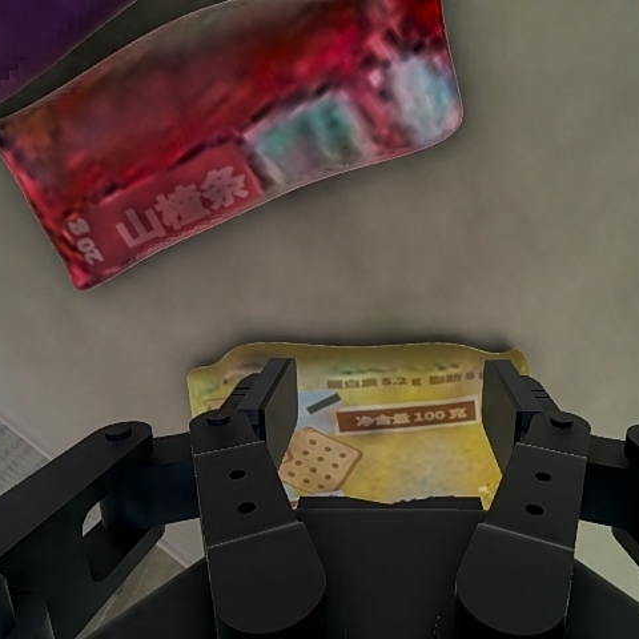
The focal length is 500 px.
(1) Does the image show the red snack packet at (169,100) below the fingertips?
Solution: No.
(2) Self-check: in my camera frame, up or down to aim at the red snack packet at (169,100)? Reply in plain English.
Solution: That's a move up.
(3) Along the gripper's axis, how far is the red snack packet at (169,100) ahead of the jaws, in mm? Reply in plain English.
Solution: Roughly 35 mm ahead of the tips.
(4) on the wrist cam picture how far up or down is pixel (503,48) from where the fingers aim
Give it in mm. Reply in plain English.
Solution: Nudge it 104 mm up.
